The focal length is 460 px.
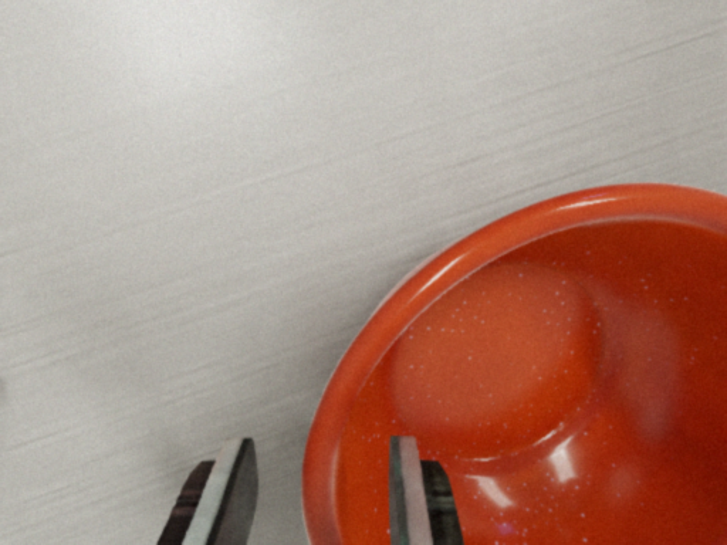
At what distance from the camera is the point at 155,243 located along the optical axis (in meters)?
0.149

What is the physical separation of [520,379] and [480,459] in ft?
0.135

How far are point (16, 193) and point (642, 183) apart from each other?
170 mm

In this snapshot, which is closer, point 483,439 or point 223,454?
point 223,454

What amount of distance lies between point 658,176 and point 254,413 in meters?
0.178

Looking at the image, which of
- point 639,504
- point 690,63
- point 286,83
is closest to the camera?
point 286,83

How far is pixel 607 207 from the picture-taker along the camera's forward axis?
103mm

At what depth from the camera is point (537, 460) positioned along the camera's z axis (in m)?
0.200

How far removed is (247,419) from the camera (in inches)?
7.02

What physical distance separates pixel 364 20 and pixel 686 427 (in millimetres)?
187

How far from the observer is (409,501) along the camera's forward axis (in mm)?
98

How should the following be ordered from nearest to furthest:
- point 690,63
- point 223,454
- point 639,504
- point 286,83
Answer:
point 223,454, point 286,83, point 690,63, point 639,504

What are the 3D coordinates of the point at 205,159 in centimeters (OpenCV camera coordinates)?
(-4.9, -3.5, 14.3)

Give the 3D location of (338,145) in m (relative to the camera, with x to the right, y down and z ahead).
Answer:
(-0.008, -0.041, 0.149)

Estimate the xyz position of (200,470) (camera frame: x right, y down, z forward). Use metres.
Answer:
(-0.039, 0.048, 0.111)

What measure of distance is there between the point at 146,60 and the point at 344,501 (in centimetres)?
14.4

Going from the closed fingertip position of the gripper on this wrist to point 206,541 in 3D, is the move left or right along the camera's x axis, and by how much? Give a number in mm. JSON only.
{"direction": "left", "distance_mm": 20}

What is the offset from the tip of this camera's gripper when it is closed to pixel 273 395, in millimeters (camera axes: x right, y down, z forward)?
(-24, -3, 52)

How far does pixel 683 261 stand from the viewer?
0.485ft

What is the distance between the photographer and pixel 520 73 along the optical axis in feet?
0.497

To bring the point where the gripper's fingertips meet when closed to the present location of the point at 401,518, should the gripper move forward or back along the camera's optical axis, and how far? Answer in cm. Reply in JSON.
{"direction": "back", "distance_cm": 3.0}

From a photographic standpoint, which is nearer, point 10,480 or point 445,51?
point 445,51

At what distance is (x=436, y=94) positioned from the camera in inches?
5.86

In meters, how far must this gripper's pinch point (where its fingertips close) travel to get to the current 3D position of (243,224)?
0.077

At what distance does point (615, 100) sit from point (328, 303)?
0.123 meters

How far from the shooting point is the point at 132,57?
13.0 centimetres

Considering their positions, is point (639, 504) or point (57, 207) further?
point (639, 504)
